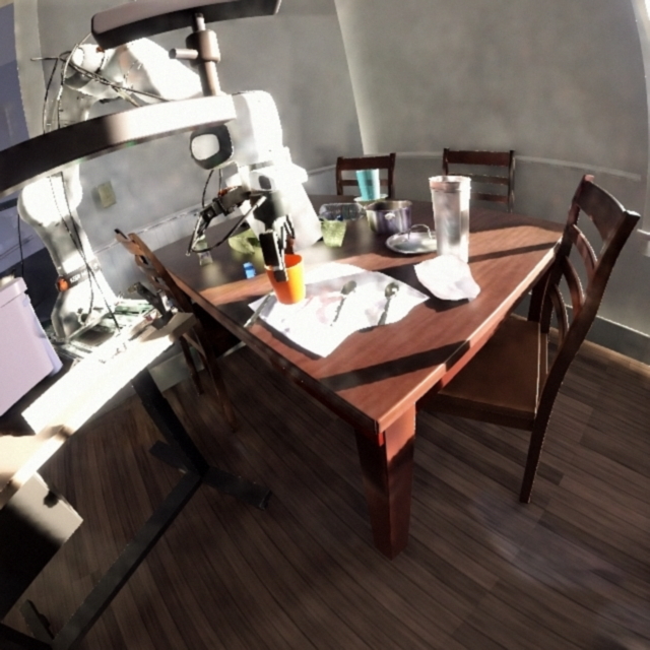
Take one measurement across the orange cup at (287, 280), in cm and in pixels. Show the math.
True size: about 6.5 cm
Opposite edges: (272, 286), (303, 274)
Size in pixels = sqrt((303 - 272)^2 + (286 - 274)^2) = 33 px
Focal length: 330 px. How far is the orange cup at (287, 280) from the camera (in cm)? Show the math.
Depth = focal length * true size / size in pixels = 330 * 6.5 / 33 = 65.0 cm
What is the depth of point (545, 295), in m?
0.85
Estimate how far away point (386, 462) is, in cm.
50.7
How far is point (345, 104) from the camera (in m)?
1.88
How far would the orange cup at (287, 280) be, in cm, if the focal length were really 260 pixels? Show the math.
Depth = focal length * true size / size in pixels = 260 * 6.5 / 33 = 51.2 cm
